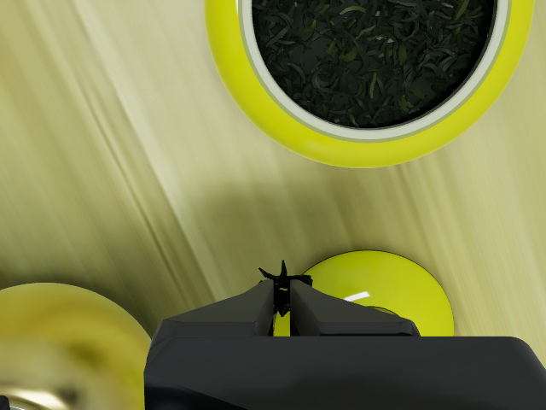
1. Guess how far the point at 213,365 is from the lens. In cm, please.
Approximately 10.9 centimetres
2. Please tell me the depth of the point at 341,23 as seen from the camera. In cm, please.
Approximately 24.1 centimetres
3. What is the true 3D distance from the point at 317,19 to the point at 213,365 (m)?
Approximately 0.169 metres
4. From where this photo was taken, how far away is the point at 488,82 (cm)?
Approximately 23.0 centimetres
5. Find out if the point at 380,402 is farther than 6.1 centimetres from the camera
Yes
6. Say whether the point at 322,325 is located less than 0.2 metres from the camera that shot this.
Yes
